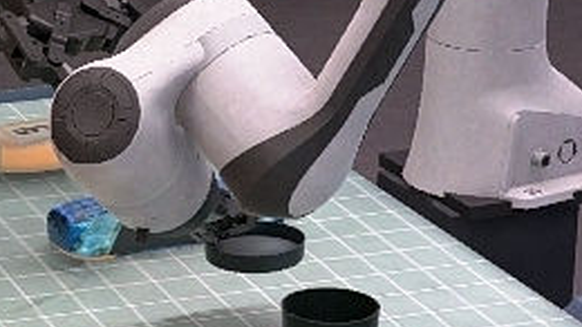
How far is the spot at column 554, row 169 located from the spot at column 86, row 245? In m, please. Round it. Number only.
0.5
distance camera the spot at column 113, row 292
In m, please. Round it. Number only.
2.3
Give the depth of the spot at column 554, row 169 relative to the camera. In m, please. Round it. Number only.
2.6
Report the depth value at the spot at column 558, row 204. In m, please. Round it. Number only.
2.6
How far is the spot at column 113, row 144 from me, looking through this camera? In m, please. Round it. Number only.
1.9
